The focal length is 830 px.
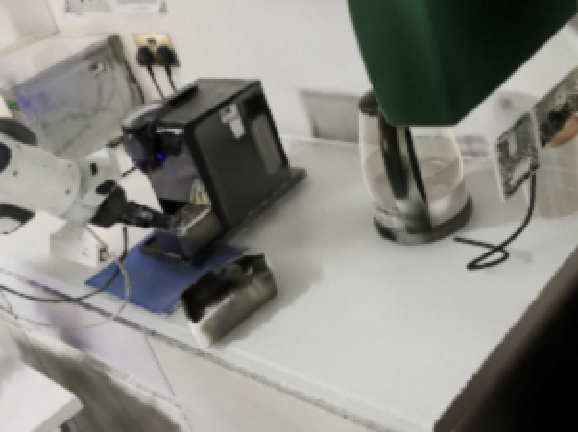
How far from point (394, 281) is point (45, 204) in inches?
20.92

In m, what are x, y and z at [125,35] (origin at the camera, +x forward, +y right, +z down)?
(2.038, -0.403, -0.445)

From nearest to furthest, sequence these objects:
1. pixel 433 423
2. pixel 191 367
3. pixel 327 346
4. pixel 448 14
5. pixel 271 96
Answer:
pixel 448 14, pixel 433 423, pixel 327 346, pixel 191 367, pixel 271 96

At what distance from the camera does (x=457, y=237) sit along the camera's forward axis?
1.30 meters

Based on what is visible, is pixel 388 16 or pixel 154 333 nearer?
pixel 388 16

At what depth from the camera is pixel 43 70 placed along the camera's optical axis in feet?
6.38

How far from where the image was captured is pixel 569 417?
1264 mm

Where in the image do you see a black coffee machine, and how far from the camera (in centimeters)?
(191, 146), 140.8 centimeters

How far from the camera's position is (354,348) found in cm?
115.2

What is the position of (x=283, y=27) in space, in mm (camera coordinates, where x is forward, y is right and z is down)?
(1641, -11, -375)

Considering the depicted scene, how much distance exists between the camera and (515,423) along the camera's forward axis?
1143 millimetres

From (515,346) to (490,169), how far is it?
0.43 meters

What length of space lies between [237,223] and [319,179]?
0.20m

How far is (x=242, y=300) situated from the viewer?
1273mm

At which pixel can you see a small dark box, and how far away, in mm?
(225, 302), 1251 mm

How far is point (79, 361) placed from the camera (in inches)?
70.64

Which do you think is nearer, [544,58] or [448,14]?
[448,14]

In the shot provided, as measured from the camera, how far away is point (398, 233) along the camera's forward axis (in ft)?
4.34

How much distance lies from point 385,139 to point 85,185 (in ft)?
1.48

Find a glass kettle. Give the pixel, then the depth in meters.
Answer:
(436, 198), 1.282 meters

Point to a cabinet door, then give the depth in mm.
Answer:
[141, 425], 1752 mm
